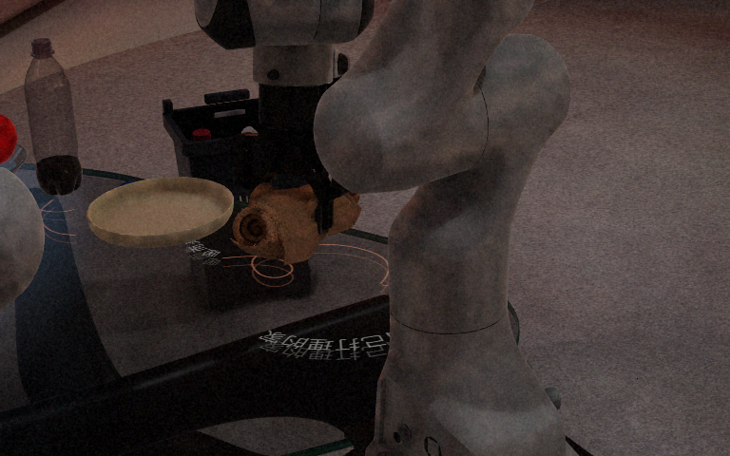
Prompt: Length of the clear bottle near (x=53, y=84) (longest side) in meters? Leave out the unit.
Response: 0.22

Prompt: How wide is the clear bottle near (x=53, y=84), so I know how far to open the claw in meters? Leave out the unit.
Response: 0.06

Prompt: Identify the one closer to the camera: the brown rolled cylinder near (x=284, y=237) or the beige plate near (x=152, y=217).
Response: brown rolled cylinder

Prompt: How far off is the clear bottle near (x=53, y=84) from whoever took this picture in meters? Leave out the unit.
Response: 1.88

